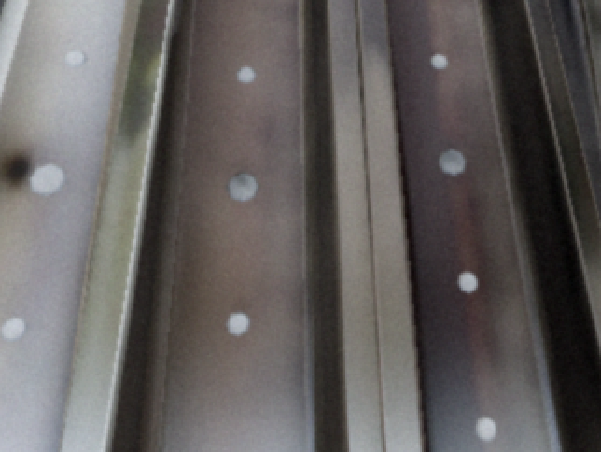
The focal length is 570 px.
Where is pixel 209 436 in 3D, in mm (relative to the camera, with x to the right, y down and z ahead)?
(-10, 25, 80)

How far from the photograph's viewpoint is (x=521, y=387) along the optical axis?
81mm

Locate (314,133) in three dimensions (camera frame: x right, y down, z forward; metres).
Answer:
(0.003, -0.015, 0.090)

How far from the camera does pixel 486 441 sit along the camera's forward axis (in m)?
0.079

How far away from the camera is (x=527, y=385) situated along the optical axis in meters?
0.081

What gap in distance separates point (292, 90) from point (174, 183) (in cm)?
2.3

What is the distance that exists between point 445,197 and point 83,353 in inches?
2.04

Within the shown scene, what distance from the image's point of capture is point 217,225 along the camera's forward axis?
87 millimetres

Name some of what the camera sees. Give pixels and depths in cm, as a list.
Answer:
- narrow rectangular tray [489, 316]: 8.4 cm

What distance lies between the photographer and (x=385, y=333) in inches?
2.74

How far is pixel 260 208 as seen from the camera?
0.290 feet

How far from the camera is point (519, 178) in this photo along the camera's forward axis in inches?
3.46

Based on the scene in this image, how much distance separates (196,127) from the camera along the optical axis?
3.59 inches
